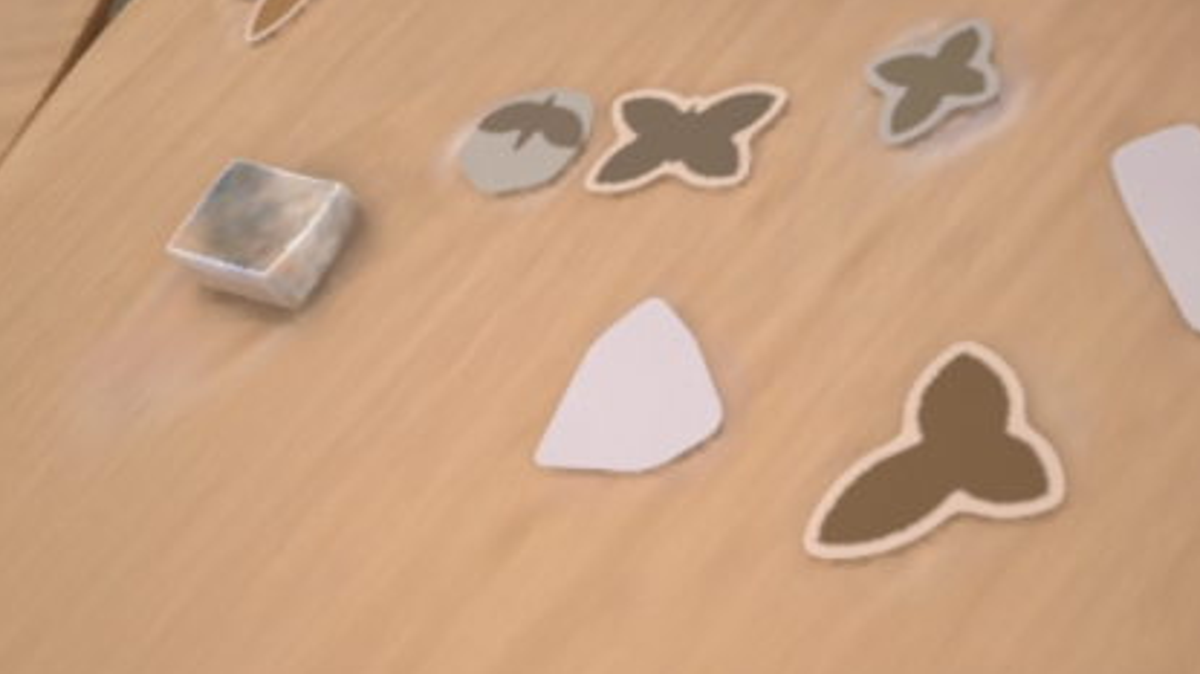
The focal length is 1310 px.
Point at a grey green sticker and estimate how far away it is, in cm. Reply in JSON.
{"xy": [938, 79], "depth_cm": 42.7}
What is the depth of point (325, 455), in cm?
45.6
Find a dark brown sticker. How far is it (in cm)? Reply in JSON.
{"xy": [981, 444], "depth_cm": 35.4}
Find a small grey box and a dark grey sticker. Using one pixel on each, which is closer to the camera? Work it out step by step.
Small grey box: pixel (232, 238), depth: about 50.4 cm
Dark grey sticker: pixel (706, 134), depth: about 45.7 cm
Compare the depths: 45.7 < 50.4
Closer: dark grey sticker
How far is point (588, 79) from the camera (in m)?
0.502
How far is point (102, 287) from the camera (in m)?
0.561
